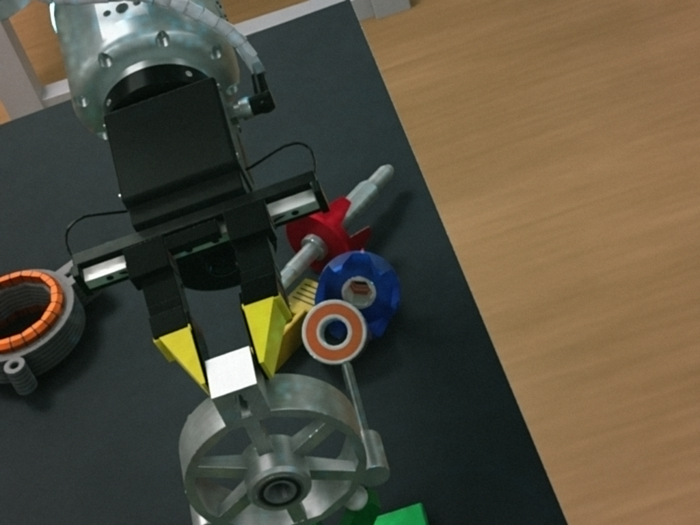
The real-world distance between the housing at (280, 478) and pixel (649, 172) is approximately 1.57 m.
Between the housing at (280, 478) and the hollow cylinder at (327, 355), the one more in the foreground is the housing.
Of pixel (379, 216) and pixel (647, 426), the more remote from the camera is pixel (647, 426).
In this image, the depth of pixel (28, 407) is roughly 1.22 m.
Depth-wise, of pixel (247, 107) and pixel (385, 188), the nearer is pixel (247, 107).
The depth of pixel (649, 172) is 2.35 m.
